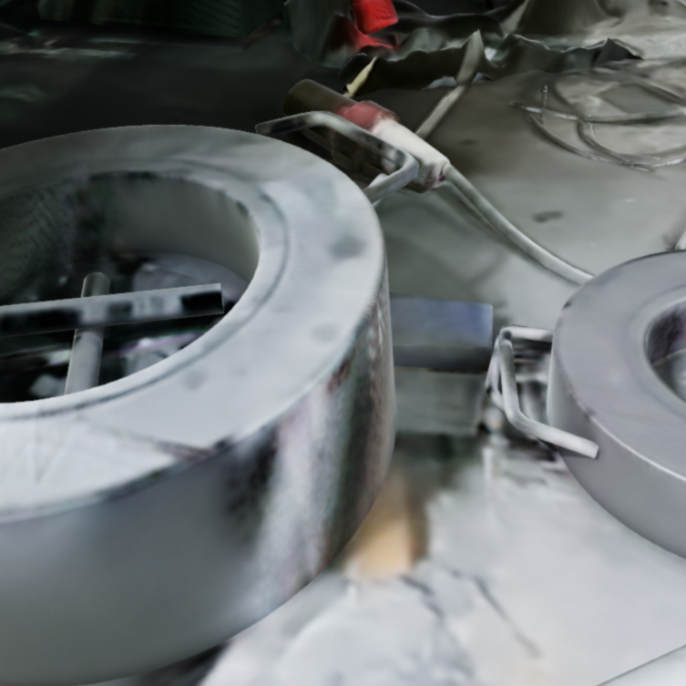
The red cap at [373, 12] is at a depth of 109.8 centimetres.
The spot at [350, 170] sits 90.5 centimetres from the camera.
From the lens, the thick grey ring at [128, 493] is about 39.9 centimetres away.
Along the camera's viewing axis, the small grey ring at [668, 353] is 64.2 centimetres out.
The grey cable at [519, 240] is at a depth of 76.3 centimetres.
